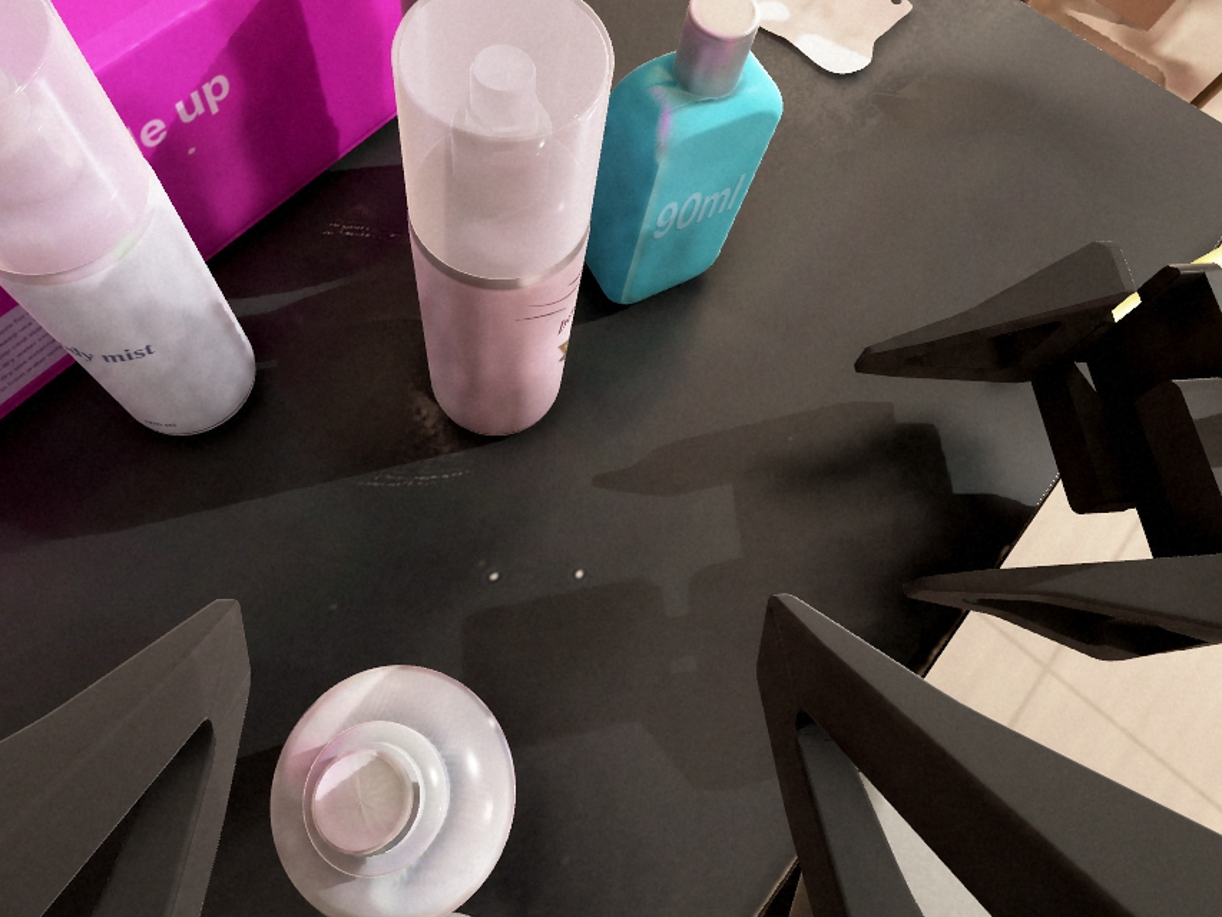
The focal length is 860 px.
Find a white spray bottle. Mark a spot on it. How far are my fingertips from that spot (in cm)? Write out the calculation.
Where the fingertips would meet: pixel (506, 633), depth ~ 11.5 cm
White spray bottle: pixel (146, 295), depth ~ 25.0 cm
Forward = object depth - fingertip depth = 25.0 - 11.5 = 13.5 cm
Right of the fingertips ~ -10.8 cm
Down from the fingertips ~ -6.0 cm
Total distance = sqrt(forward**2 + right**2 + down**2) = sqrt(13.5**2 + (-10.8)**2 + (-6.0)**2) = 18.3 cm
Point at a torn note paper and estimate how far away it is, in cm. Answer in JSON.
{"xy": [788, 2], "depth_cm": 44.1}
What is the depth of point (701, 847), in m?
0.287
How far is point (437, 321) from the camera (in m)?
0.266
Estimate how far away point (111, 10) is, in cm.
27.4
